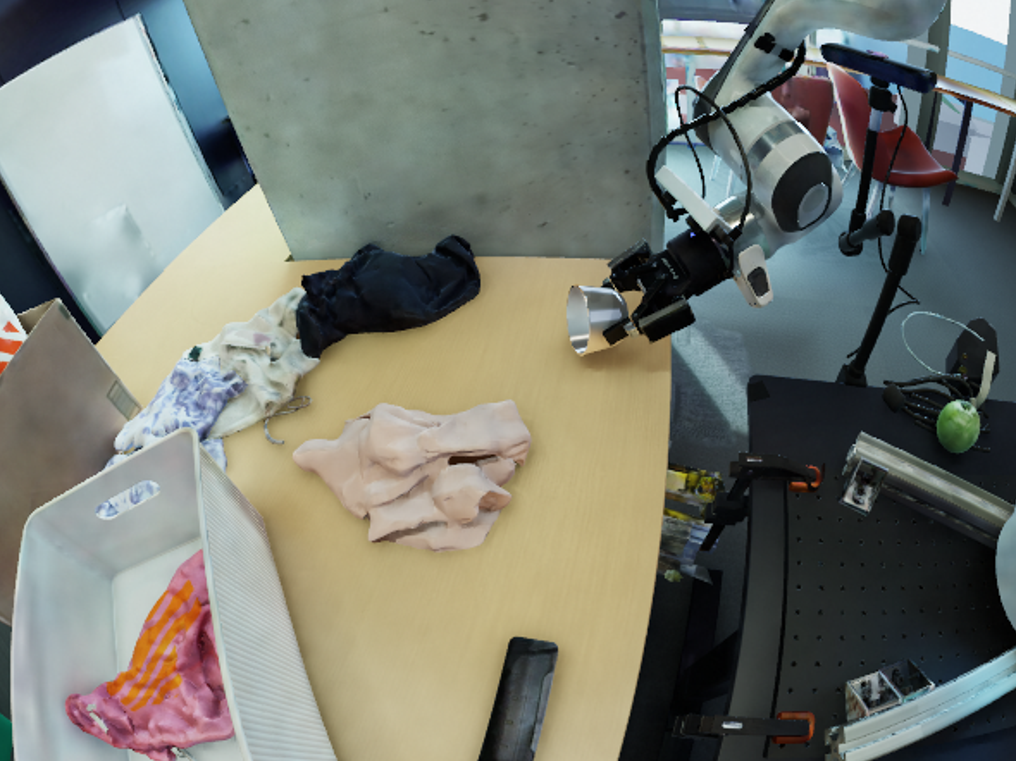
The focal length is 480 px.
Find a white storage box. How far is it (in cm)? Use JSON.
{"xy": [78, 631], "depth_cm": 39.1}
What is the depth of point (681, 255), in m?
0.491
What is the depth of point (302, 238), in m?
0.951
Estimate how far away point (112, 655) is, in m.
0.420
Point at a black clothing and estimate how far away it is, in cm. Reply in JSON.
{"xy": [422, 296], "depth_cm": 74.9}
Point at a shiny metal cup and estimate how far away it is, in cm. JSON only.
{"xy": [584, 329], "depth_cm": 60.7}
